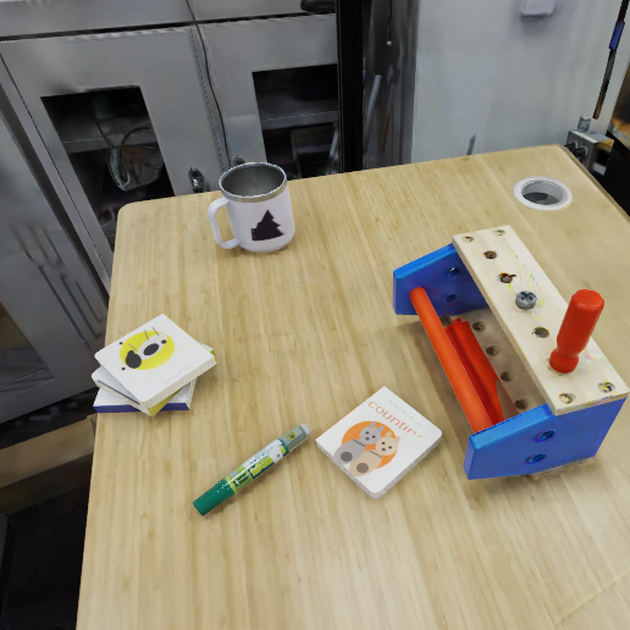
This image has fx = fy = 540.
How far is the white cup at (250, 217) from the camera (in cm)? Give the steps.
Physical span ≈ 12.1 cm
Endpoints: (241, 163), (256, 252)
Span in the image = √((256 - 241)² + (252 - 163)²) = 90 px
Depth = focal length · physical span / span in the image = 540 · 12.1 / 90 = 72.6 cm
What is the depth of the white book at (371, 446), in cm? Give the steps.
Physical span ≈ 10.1 cm
Endpoints: (343, 472), (413, 409)
Span in the image = √((413 - 343)² + (472 - 409)²) = 94 px
Depth = focal length · physical span / span in the image = 540 · 10.1 / 94 = 58.0 cm
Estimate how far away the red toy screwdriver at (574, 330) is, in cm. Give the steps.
Physical span ≈ 2.4 cm
Endpoints: (561, 324), (589, 337)
Span in the image = √((589 - 561)² + (337 - 324)²) = 31 px
Depth = focal length · physical span / span in the image = 540 · 2.4 / 31 = 41.8 cm
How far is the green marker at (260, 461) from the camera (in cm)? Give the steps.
Physical span ≈ 9.7 cm
Endpoints: (229, 485), (308, 426)
Span in the image = √((308 - 229)² + (485 - 426)²) = 99 px
Depth = focal length · physical span / span in the image = 540 · 9.7 / 99 = 52.9 cm
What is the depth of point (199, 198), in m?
0.853
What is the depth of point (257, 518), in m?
0.514
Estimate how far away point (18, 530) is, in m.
1.440
